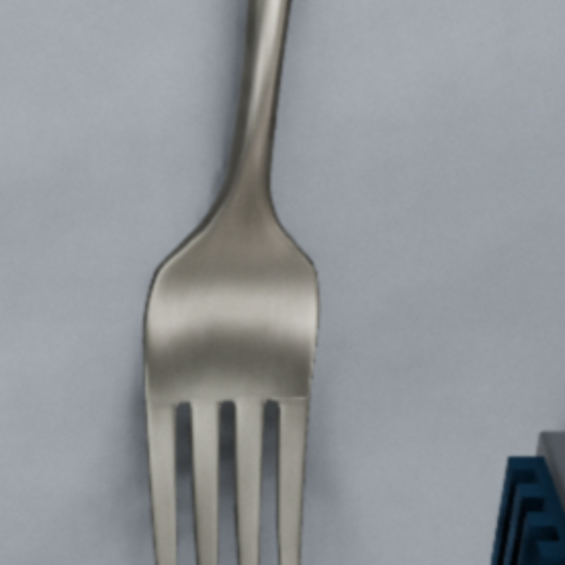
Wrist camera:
Input: how far behind the surface at x=134, y=132, depth-wise, is the surface at x=496, y=398?
a. 6.3 cm b. 3.3 cm
Output: b.
Input: What depth does the camera see the silver fork at x=238, y=297 at?
a. 20.5 cm b. 70.0 cm c. 11.1 cm d. 37.9 cm
Output: a.
Input: What is the depth value of the surface at x=189, y=54?
a. 18.6 cm b. 8.5 cm
Output: a.
Input: Does the surface at x=35, y=84 lie farther from the camera than the surface at x=119, y=502?
a. No b. Yes
Output: a.
Input: What's the depth to the surface at x=306, y=361?
a. 42.9 cm b. 21.1 cm
Output: b.
